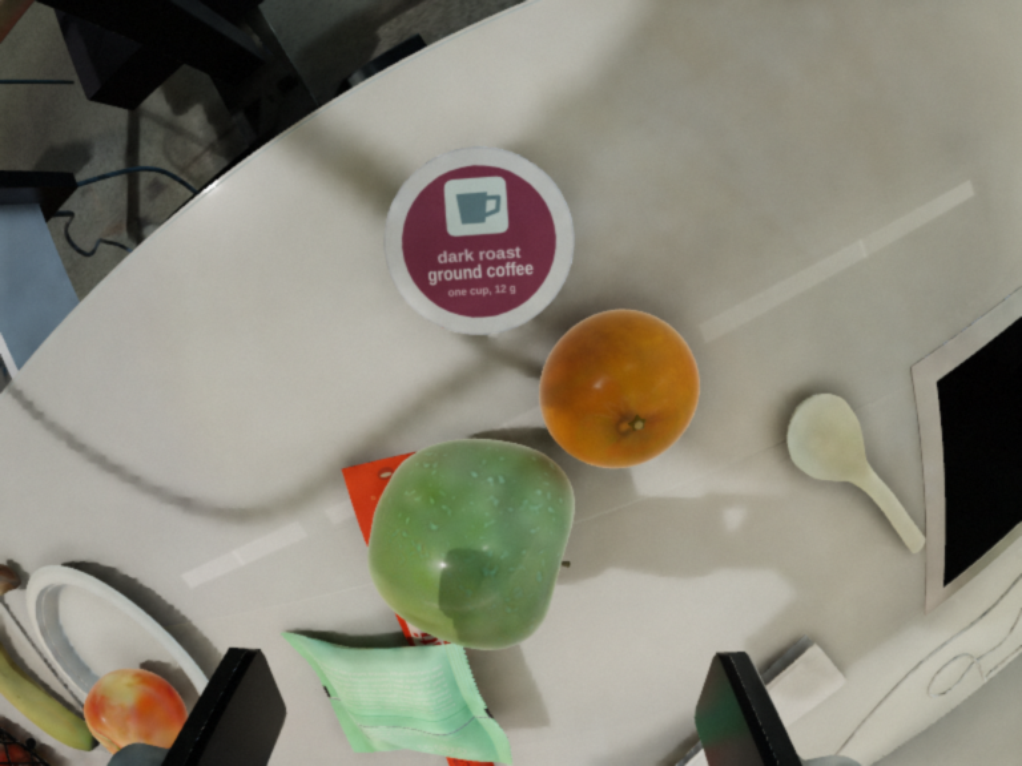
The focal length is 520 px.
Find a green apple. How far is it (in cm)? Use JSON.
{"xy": [453, 581], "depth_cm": 13.9}
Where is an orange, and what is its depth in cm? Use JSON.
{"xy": [624, 399], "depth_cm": 14.7}
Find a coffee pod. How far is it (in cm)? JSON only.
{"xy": [453, 257], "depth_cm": 13.4}
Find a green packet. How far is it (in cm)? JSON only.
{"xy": [391, 698], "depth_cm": 20.0}
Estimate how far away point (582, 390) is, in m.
0.150
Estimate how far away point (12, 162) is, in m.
0.874
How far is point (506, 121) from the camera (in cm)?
16.5
